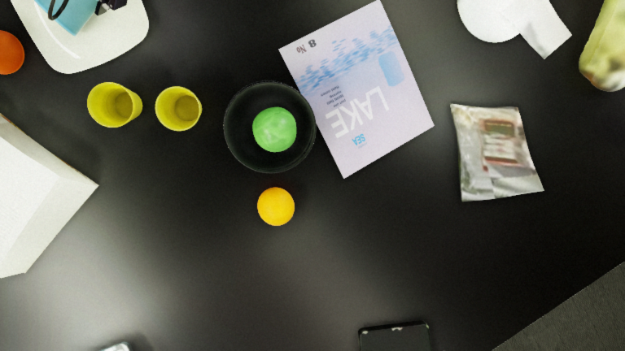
Q1. How far back from the lens is the green ball at (269, 128)?
A1. Depth: 67.5 cm.

Q2. quick q: the yellow cup at (169, 104) under 130 cm from the cam?
A2. Yes.

Q3. Estimate depth: the white napkin at (527, 17).
A3. Roughly 79.4 cm.

Q4. 51 cm — is the snack bag at (481, 171) closer than that to the camera?
A4. No.

